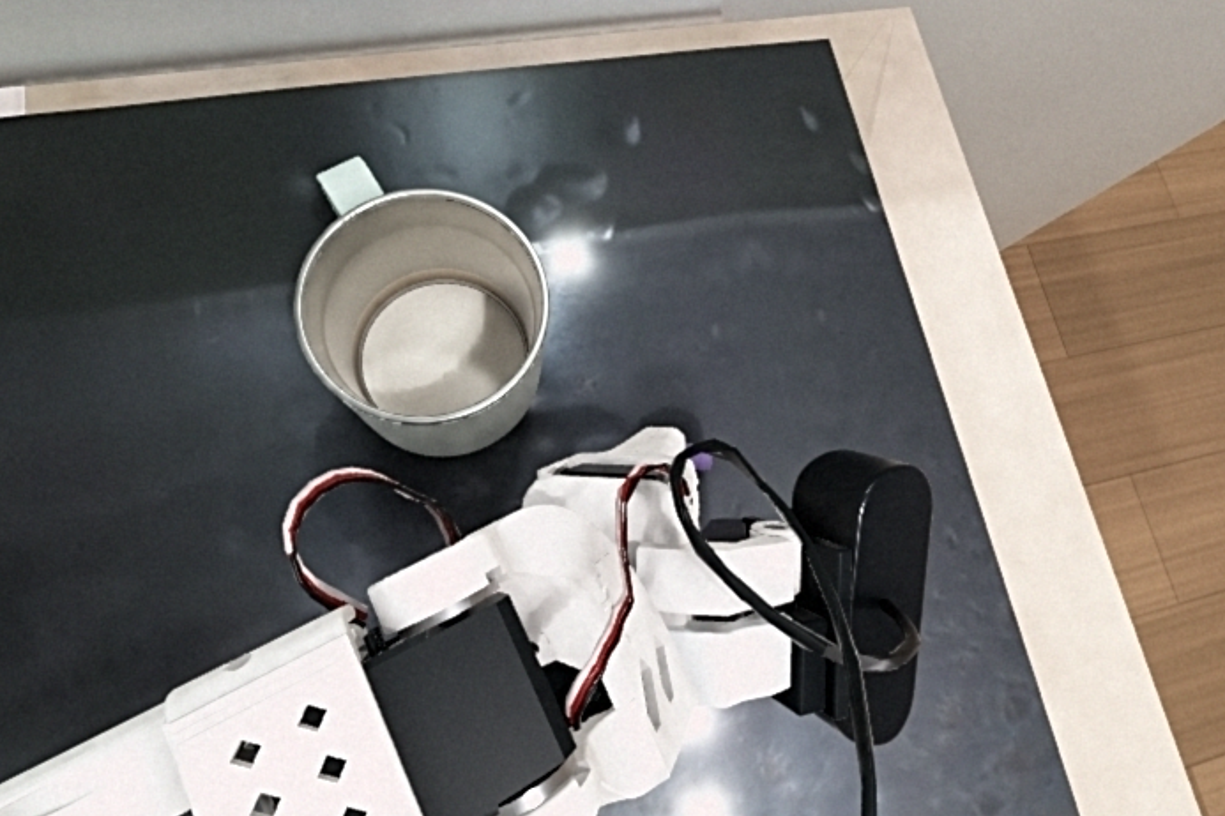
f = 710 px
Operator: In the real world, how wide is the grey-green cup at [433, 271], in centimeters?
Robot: About 8.6 centimetres.
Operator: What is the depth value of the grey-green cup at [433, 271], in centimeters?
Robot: About 32.5 centimetres.
